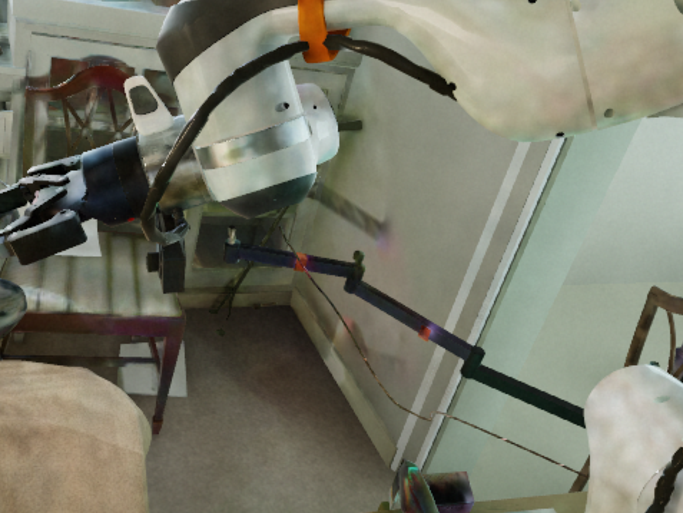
### Estimate depth: the wooden chair near x=655, y=301.
About 1.68 metres

### Now find how far the wooden chair near x=655, y=301 is from point x=447, y=360.
About 0.57 metres

### How far into the scene is point x=570, y=512, counting from the camera?
About 1.12 metres

### Measure how far point x=437, y=275 and point x=425, y=313 are from each other.
About 0.12 metres

